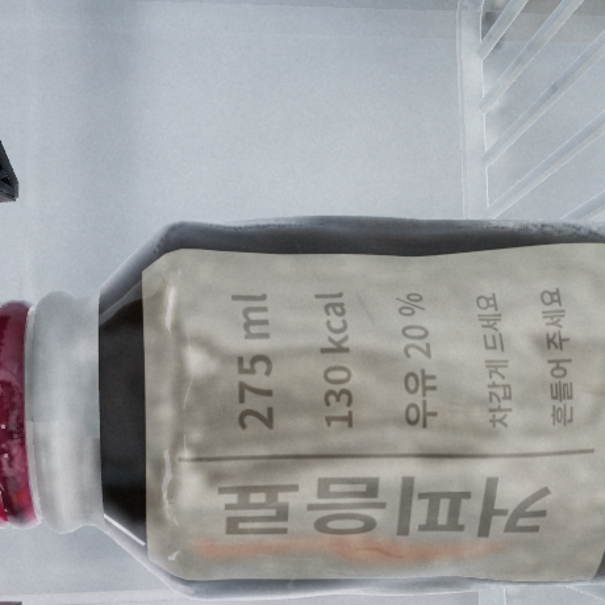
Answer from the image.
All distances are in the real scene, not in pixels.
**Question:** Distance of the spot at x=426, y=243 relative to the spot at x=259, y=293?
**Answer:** I'd say 3.0 centimetres.

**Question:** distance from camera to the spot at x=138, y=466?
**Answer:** It's 16.3 centimetres away.

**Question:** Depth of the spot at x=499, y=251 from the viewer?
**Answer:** Depth: 17.6 centimetres.

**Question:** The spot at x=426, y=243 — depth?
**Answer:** The camera is 17.9 centimetres from the spot at x=426, y=243.

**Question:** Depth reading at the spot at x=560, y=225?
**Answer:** The depth is 18.4 centimetres.

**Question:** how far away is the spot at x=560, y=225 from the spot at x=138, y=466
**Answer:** 8.0 centimetres

